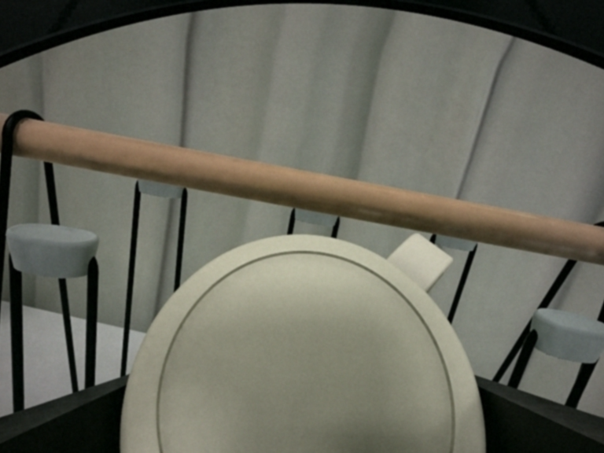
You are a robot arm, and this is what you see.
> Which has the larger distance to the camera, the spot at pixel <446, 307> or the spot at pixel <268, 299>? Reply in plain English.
The spot at pixel <446, 307>.
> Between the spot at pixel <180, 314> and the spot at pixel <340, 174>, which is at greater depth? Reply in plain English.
I think the spot at pixel <340, 174>.
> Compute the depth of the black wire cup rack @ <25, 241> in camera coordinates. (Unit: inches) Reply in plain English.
It's about 3.5 in away.
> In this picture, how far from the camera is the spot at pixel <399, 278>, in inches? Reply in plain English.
About 3.6 in.
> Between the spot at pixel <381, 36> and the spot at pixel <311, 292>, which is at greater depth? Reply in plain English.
Farther: the spot at pixel <381, 36>
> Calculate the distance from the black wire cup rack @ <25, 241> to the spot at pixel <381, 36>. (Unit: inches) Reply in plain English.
Close to 9.5 in.
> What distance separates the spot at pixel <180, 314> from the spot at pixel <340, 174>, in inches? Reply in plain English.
Roughly 7.8 in in a straight line.
